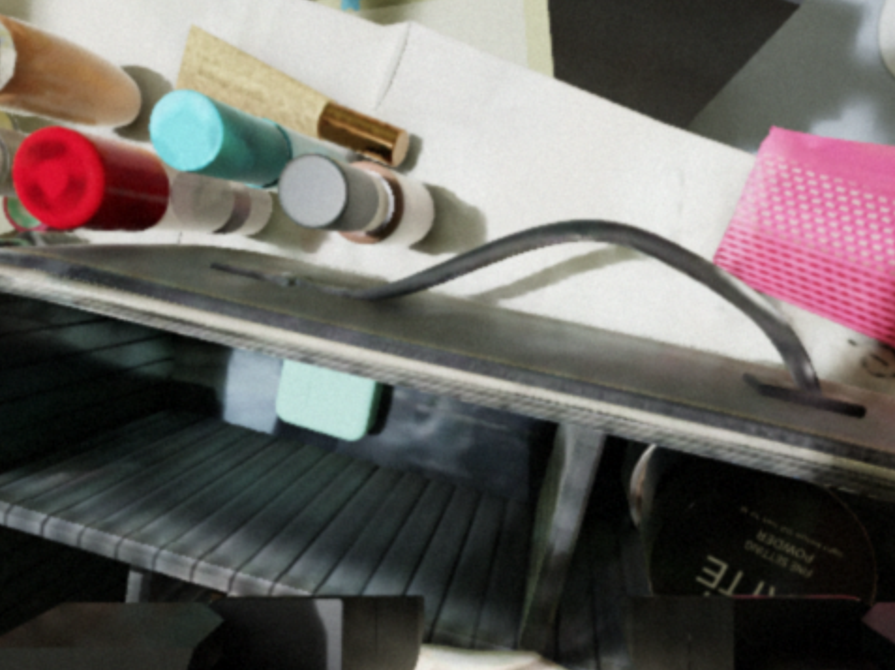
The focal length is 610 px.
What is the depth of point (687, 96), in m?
0.502
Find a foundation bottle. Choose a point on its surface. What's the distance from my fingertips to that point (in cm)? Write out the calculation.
Where the fingertips would meet: pixel (522, 609), depth ≈ 18.4 cm
Foundation bottle: pixel (81, 77), depth ≈ 29.2 cm
Ahead = object depth - fingertip depth = 29.2 - 18.4 = 10.8 cm
Right of the fingertips ≈ -20.8 cm
Down from the fingertips ≈ -20.9 cm
Straight-line distance = √(ahead² + right² + down²) = √(10.8² + (-20.8)² + (-20.9)²) = 31.4 cm
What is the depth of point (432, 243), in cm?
33.6
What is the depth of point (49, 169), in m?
0.216
